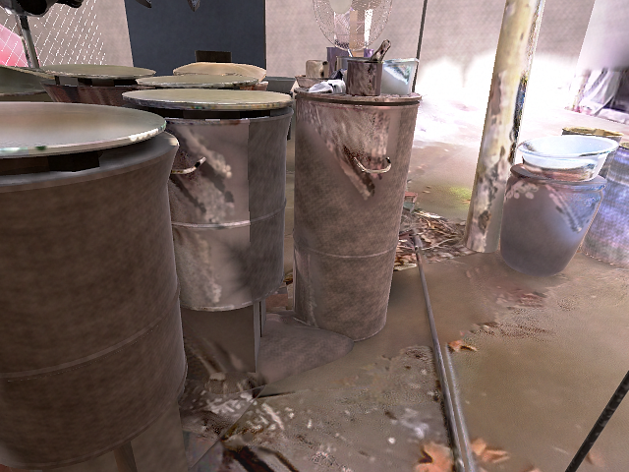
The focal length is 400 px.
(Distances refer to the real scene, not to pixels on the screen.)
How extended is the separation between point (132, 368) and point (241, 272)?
0.395m

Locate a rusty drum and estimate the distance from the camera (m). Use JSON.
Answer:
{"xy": [347, 174], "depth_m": 1.110}

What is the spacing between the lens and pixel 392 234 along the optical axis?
1.261 metres

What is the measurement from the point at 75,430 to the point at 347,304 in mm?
838

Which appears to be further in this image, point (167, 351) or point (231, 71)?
point (231, 71)

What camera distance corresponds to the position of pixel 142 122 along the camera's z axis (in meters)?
0.605

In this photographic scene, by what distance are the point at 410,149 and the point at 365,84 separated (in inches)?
10.06

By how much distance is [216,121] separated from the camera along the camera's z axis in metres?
0.817

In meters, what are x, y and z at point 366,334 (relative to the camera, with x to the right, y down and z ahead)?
(0.182, 0.345, 1.387)

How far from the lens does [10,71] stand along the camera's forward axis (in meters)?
1.903

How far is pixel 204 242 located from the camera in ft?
3.093

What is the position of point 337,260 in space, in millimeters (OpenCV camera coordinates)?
(73, 75, 1234)

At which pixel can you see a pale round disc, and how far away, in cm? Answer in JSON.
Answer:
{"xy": [92, 69], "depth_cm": 152.0}

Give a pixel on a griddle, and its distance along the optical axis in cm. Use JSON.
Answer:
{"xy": [84, 132], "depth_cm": 50.7}

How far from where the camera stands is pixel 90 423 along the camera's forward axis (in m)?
0.627

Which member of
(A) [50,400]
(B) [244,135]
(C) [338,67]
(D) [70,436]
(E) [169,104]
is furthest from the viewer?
(C) [338,67]

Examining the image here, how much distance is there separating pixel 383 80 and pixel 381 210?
0.369m

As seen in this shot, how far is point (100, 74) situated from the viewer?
1454mm

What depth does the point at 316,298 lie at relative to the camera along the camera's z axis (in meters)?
1.325

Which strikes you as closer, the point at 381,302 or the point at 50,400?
the point at 50,400
